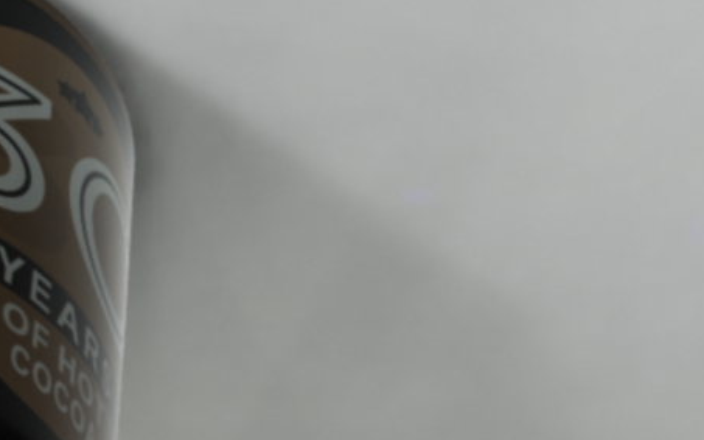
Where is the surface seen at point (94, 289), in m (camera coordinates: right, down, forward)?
(-0.036, 0.010, 0.256)

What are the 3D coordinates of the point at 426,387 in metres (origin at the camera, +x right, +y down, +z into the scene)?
(0.014, 0.032, 0.351)

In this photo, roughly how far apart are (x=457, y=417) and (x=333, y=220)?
58mm

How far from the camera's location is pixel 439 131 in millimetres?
308

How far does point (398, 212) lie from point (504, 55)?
3.7cm

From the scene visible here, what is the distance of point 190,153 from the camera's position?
1.009 ft

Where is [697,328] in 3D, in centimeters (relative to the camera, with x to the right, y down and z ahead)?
(6.4, 2.0, 34.5)

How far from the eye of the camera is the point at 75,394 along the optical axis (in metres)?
0.238

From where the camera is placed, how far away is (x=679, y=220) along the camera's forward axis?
0.326 m

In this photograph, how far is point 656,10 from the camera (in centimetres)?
29.5

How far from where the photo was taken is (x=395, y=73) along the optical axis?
0.299 metres

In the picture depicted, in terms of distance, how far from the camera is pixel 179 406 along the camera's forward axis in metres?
0.350

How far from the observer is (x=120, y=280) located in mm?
272

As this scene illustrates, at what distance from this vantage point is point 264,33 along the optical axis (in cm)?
29.2
